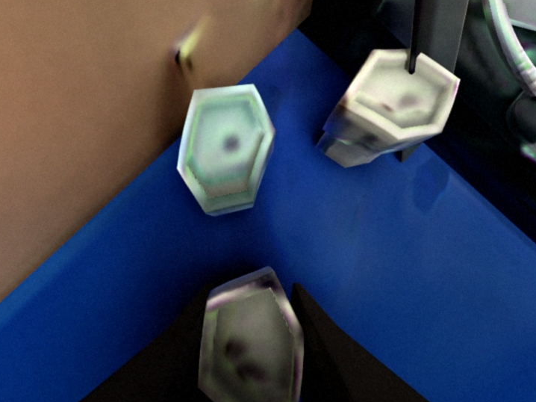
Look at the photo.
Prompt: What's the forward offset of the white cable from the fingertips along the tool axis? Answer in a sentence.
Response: Depth-wise, along the approach, the white cable lies in front of the fingers by 9.3 centimeters.

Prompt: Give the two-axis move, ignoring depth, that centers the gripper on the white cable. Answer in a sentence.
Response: The horizontal and vertical correction to target the white cable is 15.3 centimeters to the right and 11.1 centimeters up.

